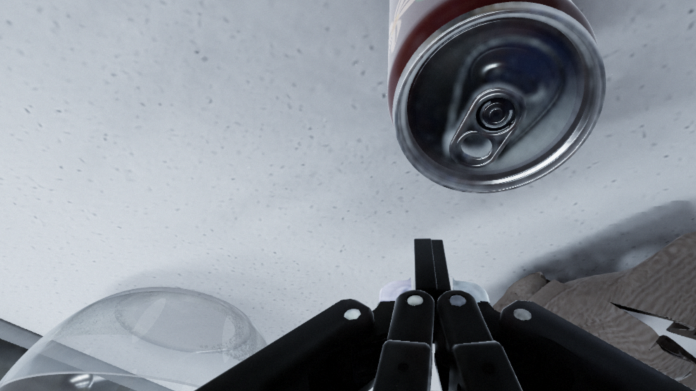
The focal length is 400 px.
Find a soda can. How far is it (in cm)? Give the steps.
Pixel: (461, 58)
Edge pixels: (388, 52), (600, 52)
Size in pixels = 600 − 388 = 212 px
Real size ≈ 5.1 cm
Distance = focal length × real size / size in pixels = 400 × 5.1 / 212 = 9.6 cm
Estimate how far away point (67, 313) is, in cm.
36.4
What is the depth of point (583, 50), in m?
0.093
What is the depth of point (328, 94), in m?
0.211
